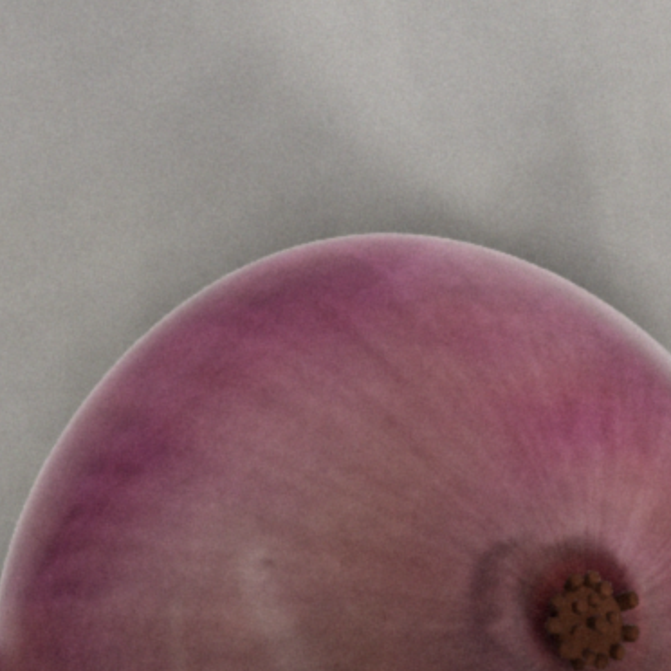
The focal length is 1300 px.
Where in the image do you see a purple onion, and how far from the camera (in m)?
(487, 662), 0.103 m

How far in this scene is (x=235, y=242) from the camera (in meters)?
0.169

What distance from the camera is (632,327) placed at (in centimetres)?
13.2

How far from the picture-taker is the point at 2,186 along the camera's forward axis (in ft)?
0.564

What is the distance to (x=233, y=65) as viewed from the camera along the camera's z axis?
0.554ft

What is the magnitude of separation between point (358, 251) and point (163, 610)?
4.1cm

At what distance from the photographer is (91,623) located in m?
0.106

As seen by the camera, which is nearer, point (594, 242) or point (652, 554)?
point (652, 554)

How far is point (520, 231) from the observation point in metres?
0.166

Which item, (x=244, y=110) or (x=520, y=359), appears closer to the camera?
(x=520, y=359)

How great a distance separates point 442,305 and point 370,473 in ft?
0.063

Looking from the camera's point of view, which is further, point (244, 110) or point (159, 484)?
point (244, 110)

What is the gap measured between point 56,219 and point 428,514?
0.084 meters

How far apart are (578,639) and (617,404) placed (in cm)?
2.2

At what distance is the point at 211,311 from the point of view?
0.122 m

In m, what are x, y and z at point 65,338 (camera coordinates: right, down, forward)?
(-0.035, 0.000, 0.172)

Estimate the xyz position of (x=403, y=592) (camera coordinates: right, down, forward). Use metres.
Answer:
(0.005, 0.020, 0.103)

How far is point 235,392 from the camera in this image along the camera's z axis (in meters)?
0.111
